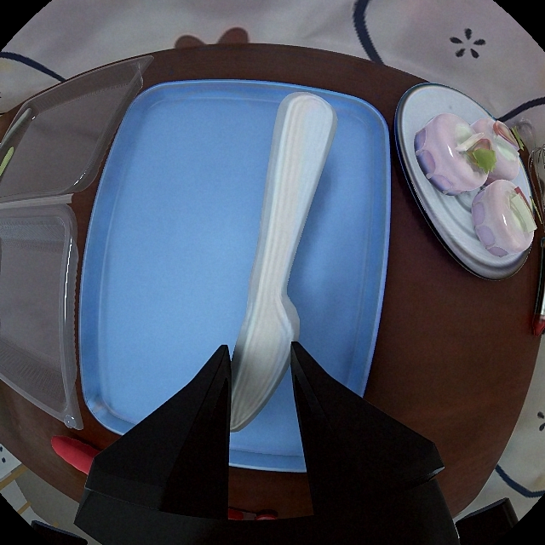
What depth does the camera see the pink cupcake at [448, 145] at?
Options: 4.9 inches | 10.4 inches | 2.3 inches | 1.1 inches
4.9 inches
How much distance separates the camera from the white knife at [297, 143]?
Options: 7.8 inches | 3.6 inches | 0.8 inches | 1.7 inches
3.6 inches
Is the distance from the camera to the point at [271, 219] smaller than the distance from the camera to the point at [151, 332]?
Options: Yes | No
Yes
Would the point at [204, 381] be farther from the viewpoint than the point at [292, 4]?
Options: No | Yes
No
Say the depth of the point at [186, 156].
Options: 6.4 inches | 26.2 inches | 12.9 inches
6.4 inches
